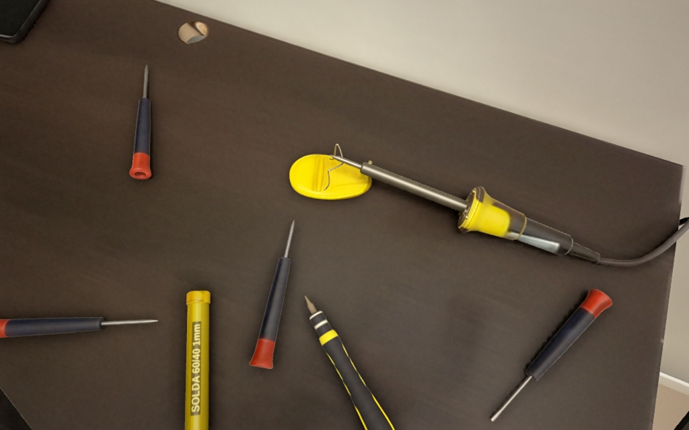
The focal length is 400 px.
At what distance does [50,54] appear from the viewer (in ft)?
1.264

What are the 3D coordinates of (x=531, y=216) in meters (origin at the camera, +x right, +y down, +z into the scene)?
(0.151, 0.001, 0.324)

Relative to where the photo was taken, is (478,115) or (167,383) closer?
(167,383)

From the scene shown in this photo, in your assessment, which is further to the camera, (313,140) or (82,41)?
(82,41)

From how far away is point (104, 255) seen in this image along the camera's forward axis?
0.312m

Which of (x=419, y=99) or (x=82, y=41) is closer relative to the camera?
(x=419, y=99)

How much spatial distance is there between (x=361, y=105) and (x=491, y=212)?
152 millimetres

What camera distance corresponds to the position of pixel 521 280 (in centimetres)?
30.5

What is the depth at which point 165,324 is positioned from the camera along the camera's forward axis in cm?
29.2

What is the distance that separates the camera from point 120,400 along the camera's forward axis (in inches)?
10.78

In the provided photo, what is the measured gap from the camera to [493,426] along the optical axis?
268mm

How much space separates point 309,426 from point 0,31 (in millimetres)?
467

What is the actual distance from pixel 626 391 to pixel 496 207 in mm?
153

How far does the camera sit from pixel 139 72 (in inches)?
14.85

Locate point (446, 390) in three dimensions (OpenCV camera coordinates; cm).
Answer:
(7.0, 12.1, 27.6)

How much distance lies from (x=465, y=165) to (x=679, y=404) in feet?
3.399

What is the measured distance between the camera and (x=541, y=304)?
298 millimetres
